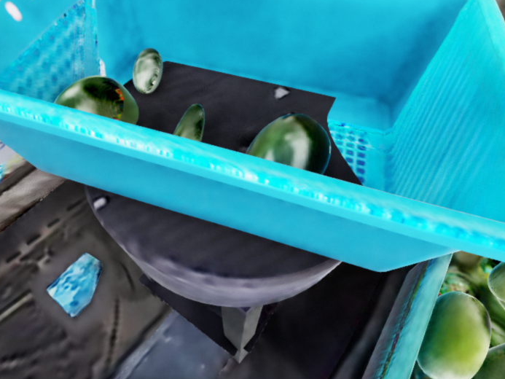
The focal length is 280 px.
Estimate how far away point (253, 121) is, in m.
0.286
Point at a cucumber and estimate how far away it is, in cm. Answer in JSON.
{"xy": [145, 65], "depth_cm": 29.1}
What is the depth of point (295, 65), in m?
0.303
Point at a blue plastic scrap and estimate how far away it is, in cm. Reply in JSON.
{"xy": [68, 291], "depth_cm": 62.1}
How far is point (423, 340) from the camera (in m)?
0.179
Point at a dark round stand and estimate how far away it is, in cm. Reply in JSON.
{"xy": [163, 248], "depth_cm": 20.9}
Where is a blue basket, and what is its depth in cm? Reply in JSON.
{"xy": [437, 170], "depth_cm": 18.9}
